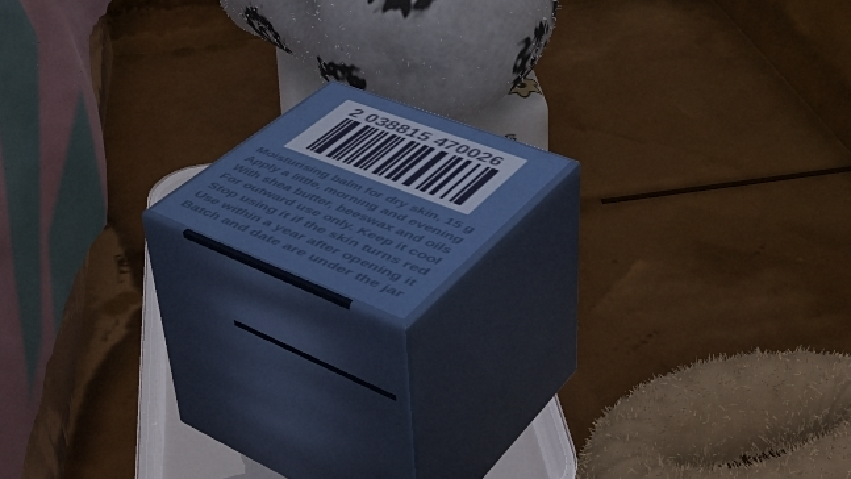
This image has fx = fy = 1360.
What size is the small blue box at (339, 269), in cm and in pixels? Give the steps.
Real size: about 5.2 cm
Opposite edges: (181, 185), (560, 388)
Size in pixels = sqrt((560 - 181)^2 + (388 - 185)^2) = 430 px
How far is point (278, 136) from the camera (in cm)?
16.4
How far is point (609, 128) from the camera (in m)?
0.258
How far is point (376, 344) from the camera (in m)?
0.137
